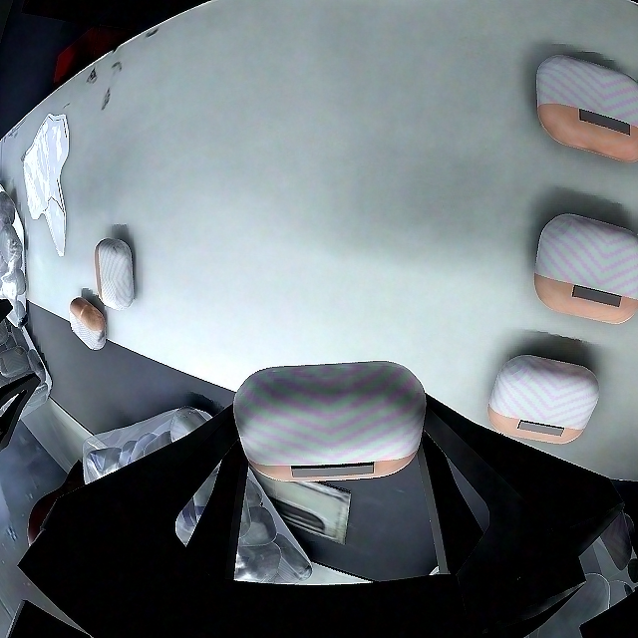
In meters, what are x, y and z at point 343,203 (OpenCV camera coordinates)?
(0.013, -0.061, 0.166)

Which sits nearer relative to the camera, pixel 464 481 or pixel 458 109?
pixel 458 109

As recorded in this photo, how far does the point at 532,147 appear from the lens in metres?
0.119

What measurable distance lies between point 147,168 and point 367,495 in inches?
11.94

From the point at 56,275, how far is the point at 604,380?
53.5 cm

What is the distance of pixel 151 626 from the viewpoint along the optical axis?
2.6 cm

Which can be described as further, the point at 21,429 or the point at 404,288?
the point at 21,429

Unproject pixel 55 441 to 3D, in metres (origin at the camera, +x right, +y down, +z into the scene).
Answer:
(-0.636, 0.295, 0.576)

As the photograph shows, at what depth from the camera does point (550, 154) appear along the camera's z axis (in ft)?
0.382

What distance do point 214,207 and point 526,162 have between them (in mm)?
183

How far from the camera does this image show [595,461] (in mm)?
145

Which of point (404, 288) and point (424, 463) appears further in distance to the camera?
point (404, 288)

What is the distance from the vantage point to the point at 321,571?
0.286 metres

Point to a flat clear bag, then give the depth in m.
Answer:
(46,190), 0.283 m

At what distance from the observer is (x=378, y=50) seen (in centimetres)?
13.1

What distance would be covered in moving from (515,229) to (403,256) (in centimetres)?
6.0

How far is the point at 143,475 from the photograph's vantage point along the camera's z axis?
0.056 metres

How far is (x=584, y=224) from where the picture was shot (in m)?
0.106
